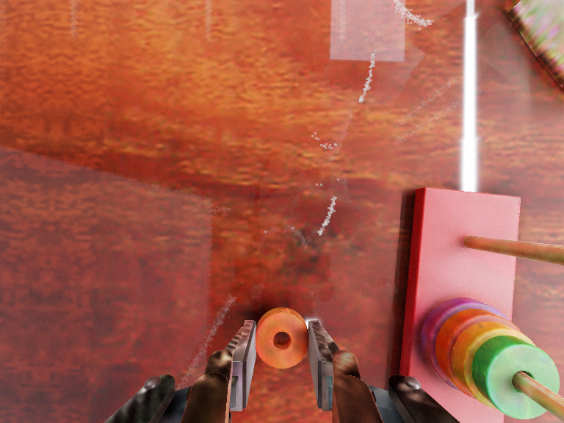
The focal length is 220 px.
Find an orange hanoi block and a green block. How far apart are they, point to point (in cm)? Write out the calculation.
Orange hanoi block: pixel (296, 349), depth ≈ 11.9 cm
Green block: pixel (500, 390), depth ≈ 10.0 cm
Difference across the image ≈ 9.2 cm
Depth difference = 11.9 − 10.0 = 1.9 cm
Total distance = √(difference across the image² + depth difference²) = √(9.2² + 1.9²) = 9.4 cm
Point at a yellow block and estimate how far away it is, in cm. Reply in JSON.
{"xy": [470, 347], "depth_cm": 10.8}
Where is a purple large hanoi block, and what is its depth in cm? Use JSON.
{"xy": [434, 329], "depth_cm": 12.5}
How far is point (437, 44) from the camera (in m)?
0.149
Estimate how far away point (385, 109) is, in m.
0.148
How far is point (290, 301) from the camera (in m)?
0.144
